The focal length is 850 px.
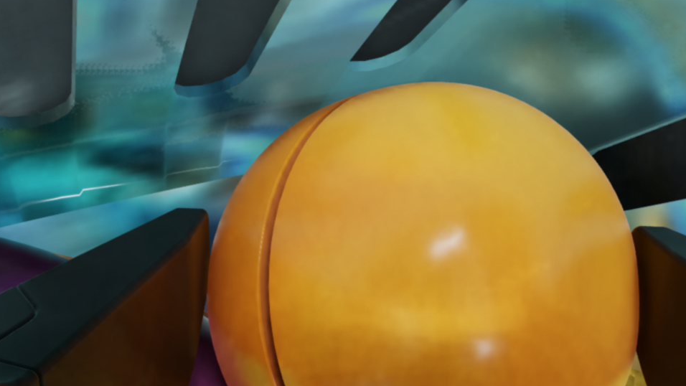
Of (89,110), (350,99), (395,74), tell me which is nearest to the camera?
(350,99)

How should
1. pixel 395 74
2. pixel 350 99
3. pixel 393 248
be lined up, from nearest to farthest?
pixel 393 248 < pixel 350 99 < pixel 395 74

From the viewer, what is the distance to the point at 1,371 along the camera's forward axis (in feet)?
0.201

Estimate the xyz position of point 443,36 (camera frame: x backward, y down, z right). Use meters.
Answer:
(-0.145, -0.027, 0.017)

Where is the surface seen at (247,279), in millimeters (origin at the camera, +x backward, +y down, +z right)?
(-100, 10, -11)

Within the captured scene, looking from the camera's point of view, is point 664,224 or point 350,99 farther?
point 664,224

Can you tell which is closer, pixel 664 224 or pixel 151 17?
pixel 151 17

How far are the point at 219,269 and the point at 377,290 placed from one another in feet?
0.083

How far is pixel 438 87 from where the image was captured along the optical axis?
0.351 ft

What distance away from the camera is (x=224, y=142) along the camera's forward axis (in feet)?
0.503

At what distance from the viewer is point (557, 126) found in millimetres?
107

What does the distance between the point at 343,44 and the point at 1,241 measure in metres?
0.060

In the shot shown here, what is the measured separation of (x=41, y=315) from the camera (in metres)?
0.072

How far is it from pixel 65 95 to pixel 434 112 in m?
0.078

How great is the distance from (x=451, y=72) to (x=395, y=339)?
0.272 feet

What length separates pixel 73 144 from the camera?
14.1cm

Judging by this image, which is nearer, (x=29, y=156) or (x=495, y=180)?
(x=495, y=180)

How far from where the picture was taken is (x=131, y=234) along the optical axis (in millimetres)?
97

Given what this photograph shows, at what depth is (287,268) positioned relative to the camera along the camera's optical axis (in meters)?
0.096

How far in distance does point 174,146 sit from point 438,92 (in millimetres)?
61

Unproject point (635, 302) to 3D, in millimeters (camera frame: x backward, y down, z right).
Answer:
(-107, 14, 37)

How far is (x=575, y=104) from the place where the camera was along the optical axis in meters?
0.157
